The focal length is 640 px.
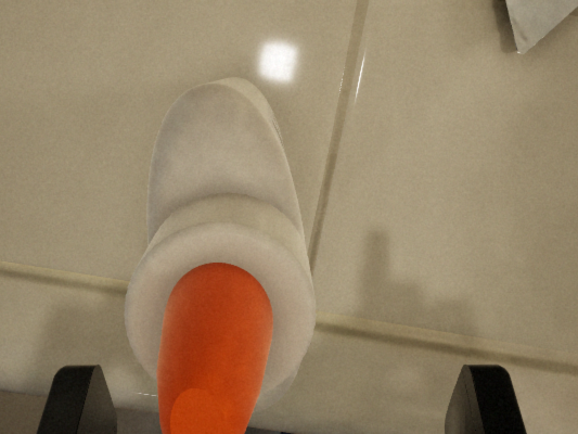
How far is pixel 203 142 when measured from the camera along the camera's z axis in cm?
9.9

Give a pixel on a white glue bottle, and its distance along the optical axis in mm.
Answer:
(216, 118), 100 mm

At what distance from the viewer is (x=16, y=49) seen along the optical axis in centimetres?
18.9

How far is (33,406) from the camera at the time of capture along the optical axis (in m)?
1.213

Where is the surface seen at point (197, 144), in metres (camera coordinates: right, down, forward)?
(-0.014, -0.011, 0.099)

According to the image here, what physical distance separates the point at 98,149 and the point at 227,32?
0.053 meters

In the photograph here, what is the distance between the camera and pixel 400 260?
20.8 centimetres

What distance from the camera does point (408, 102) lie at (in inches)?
7.73

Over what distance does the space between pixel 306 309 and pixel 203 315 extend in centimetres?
2.0

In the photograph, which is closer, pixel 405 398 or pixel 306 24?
pixel 306 24

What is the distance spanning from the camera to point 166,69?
0.192 metres

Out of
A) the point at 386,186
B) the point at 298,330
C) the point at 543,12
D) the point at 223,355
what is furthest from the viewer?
the point at 386,186

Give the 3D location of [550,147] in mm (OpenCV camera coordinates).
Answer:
(82, -22, 201)

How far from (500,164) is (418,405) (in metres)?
0.085

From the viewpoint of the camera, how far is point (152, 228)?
0.333ft

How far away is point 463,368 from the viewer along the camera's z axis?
0.104 metres

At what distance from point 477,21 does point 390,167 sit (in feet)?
0.165

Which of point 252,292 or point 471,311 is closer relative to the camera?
point 252,292
